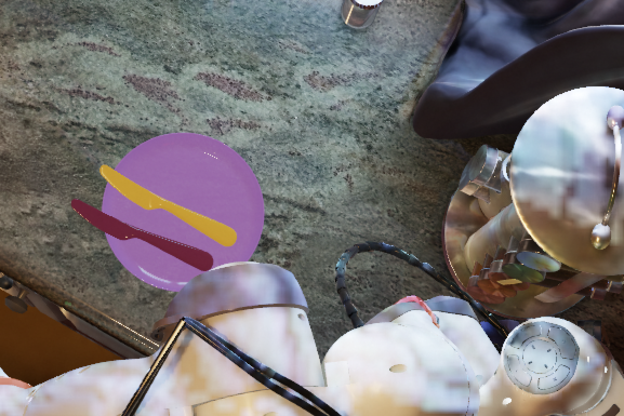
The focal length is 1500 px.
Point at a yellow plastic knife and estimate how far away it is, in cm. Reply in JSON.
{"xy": [225, 236], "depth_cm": 172.0}
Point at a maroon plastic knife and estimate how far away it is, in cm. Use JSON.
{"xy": [188, 257], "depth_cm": 170.9}
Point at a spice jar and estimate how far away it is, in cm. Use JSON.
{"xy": [353, 11], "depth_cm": 173.8}
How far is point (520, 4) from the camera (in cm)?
177.2
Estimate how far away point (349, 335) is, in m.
1.168
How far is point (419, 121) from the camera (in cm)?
176.3
